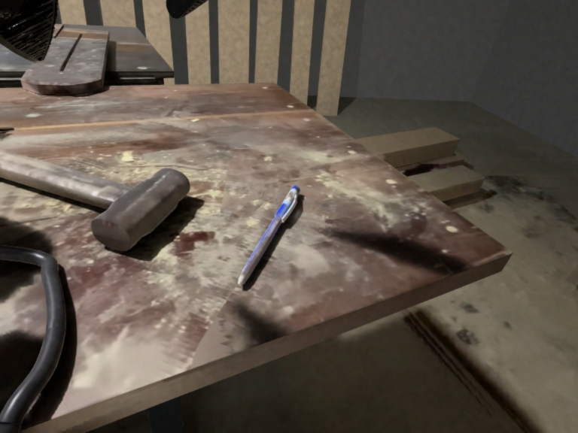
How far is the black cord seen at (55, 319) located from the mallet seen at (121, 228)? 7.4 cm
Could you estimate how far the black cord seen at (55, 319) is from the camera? 21.2 cm
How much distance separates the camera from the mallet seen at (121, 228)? 26.4 cm
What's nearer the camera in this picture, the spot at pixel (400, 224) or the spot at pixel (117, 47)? the spot at pixel (400, 224)
